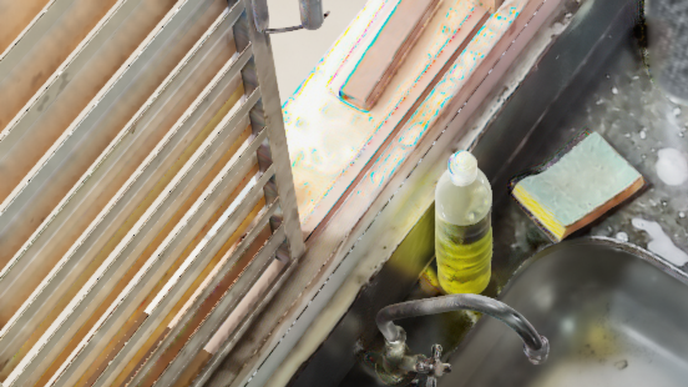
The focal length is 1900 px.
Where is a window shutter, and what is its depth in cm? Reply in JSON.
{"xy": [162, 53], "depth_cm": 132.4}
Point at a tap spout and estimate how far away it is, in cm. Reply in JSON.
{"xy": [537, 350], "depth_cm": 163.0}
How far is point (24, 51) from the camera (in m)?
1.133
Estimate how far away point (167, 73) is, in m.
1.346
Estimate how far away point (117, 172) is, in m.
1.358
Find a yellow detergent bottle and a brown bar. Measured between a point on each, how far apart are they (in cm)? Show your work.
Yellow detergent bottle: pixel (466, 265), depth ≈ 182.0 cm
Brown bar: pixel (415, 15), depth ≈ 182.4 cm
Offset across the image ≈ 24.4 cm
Depth offset = 182.4 - 182.0 = 0.4 cm
Straight-line distance = √(offset across the image² + depth offset²) = √(24.4² + 0.4²) = 24.4 cm
